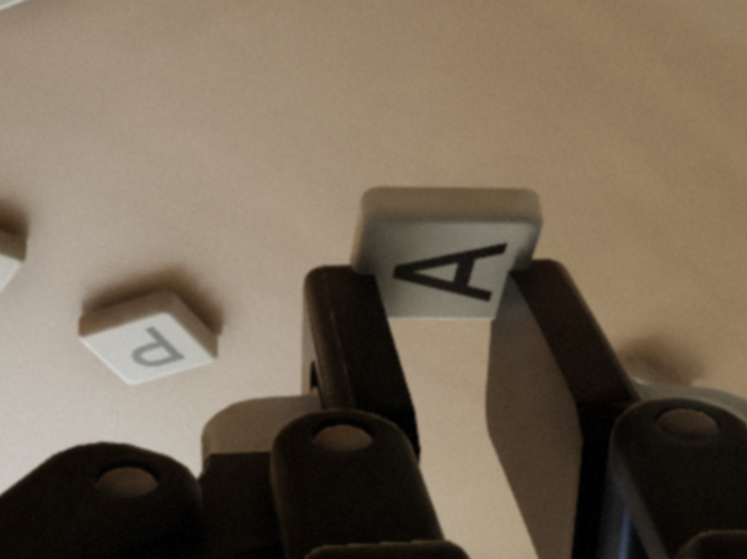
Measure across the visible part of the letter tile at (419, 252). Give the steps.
Physical size ≈ 1.9 cm
Edges: (351, 252), (532, 254)
Apparent size = √((532 - 351)² + (254 - 252)²) = 181 px
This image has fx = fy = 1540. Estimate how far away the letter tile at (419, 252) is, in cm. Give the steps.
Distance = focal length × physical size / apparent size = 1540 × 1.9 / 181 = 16.2 cm
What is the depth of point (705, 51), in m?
0.212
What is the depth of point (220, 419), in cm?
14.3
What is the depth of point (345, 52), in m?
0.213
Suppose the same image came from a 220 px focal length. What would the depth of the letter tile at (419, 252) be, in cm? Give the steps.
Distance = focal length × physical size / apparent size = 220 × 1.9 / 181 = 2.3 cm
